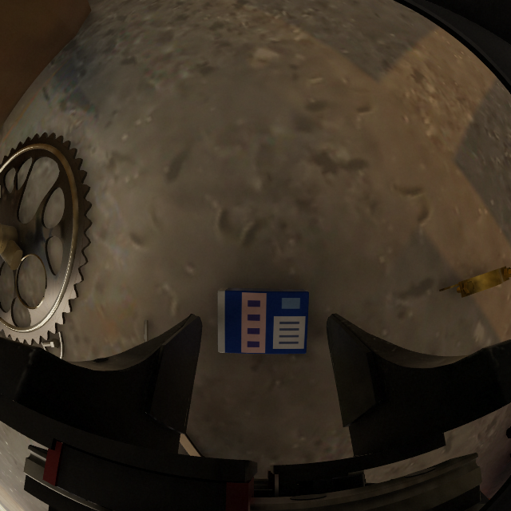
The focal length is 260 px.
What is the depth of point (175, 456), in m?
0.024
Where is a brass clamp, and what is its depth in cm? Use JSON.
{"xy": [473, 287], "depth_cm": 14.1}
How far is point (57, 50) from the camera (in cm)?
17.5
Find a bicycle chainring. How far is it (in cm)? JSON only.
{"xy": [53, 306], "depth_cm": 16.8}
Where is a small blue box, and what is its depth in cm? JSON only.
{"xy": [281, 310], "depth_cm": 15.3}
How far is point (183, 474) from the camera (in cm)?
2.3
